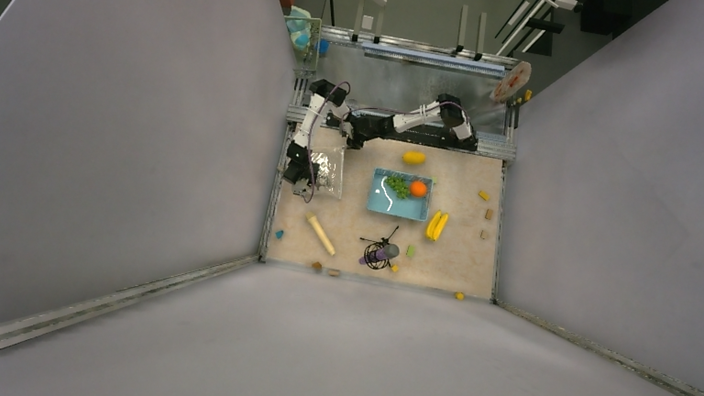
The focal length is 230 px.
measured depth of the light blue plastic basket located at (390, 205): 115 cm
nearer the camera, the surface at (516, 343) or the yellow bananas located at (433, 233): the surface at (516, 343)
the surface at (668, 315) distance from viewpoint: 55 cm
the black microphone stand located at (387, 243) depth: 93 cm
the surface at (33, 179) or the surface at (651, 65) in front: the surface at (33, 179)
